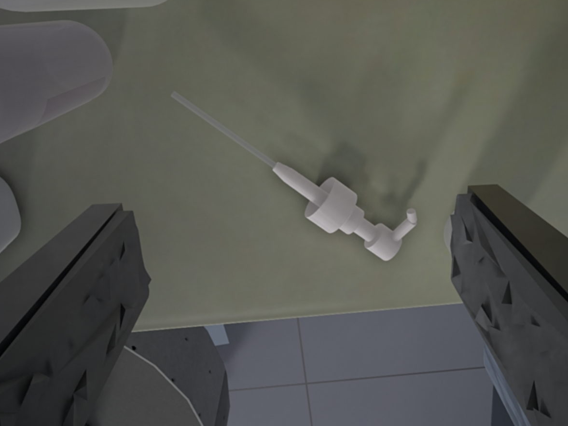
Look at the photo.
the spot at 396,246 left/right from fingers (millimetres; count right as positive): +52
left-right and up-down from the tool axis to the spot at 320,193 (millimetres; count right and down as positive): +11, +56
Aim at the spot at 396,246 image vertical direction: down
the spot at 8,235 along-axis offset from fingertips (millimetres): 159
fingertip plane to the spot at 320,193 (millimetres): 160
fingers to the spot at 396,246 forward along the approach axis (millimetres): 157
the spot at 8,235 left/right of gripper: left
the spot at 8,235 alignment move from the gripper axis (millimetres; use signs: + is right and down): -149, +77
